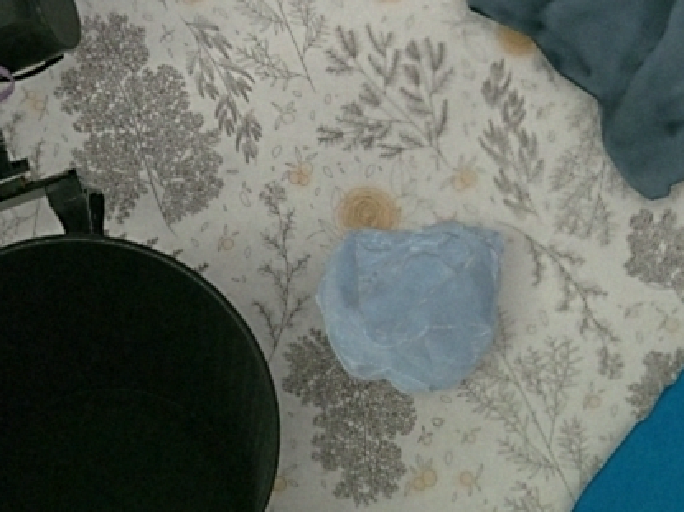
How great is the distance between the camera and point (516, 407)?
88.02 inches

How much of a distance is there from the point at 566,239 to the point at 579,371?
0.089 meters

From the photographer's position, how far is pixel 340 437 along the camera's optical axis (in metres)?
2.232

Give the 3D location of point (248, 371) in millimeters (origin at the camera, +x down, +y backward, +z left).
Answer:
(67, -2006, 54)

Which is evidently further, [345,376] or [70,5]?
[345,376]

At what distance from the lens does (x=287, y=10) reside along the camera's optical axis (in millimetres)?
2310

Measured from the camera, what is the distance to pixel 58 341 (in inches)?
84.24

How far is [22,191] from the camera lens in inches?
80.22

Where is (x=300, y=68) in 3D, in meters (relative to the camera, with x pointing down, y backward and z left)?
(-0.124, -2.299, 0.027)

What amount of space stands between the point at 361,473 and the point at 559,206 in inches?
8.65

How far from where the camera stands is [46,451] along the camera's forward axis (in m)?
2.228

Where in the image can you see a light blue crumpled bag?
(378, 293)

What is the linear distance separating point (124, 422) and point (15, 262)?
25.8 cm

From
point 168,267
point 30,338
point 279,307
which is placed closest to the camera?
point 168,267

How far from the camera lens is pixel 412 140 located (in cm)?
228.4

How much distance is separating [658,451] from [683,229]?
153 millimetres

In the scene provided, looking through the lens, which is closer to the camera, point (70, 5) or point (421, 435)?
point (70, 5)

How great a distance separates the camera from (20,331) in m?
2.100
